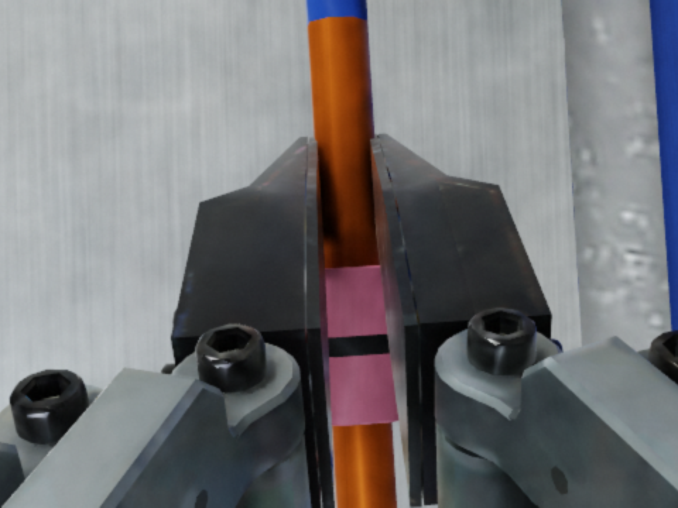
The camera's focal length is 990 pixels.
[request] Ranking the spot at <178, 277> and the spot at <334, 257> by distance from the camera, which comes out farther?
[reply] the spot at <178, 277>
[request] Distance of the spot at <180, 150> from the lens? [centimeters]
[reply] around 19 centimeters
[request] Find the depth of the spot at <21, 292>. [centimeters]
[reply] around 19 centimeters
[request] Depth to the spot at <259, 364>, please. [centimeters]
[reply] around 7 centimeters
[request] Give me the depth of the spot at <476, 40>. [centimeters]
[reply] around 20 centimeters
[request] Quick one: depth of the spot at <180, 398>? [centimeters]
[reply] around 6 centimeters
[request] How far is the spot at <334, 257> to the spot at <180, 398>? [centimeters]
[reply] around 7 centimeters
